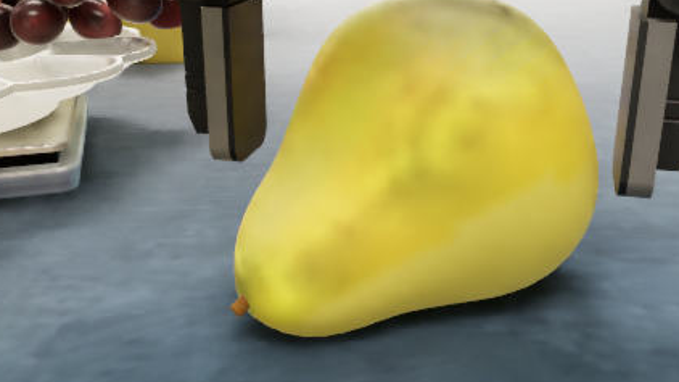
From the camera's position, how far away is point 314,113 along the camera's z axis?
176mm

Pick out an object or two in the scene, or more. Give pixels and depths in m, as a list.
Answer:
- yellow pear (378,158): 0.163 m

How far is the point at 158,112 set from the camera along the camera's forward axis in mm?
353

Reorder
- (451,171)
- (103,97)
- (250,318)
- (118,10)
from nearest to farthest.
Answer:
(451,171) < (250,318) < (118,10) < (103,97)

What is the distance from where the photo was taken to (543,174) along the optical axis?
0.528 feet

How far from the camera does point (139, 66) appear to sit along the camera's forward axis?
0.443 metres

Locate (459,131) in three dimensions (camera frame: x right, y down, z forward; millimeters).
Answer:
(24, -12, 158)

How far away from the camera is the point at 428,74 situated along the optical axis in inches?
6.32

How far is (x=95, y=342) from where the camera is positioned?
175mm

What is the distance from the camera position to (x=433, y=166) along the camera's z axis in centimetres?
16.0

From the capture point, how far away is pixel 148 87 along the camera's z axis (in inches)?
15.59

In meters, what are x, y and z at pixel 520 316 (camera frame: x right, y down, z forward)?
(0.041, 0.029, 0.184)

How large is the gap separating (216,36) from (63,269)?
3.08 inches

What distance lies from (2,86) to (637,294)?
0.184 metres

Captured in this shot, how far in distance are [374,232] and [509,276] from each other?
0.034 metres

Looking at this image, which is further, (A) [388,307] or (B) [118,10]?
(B) [118,10]

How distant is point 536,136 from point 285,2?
1.777 ft

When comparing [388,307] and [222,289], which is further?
[222,289]
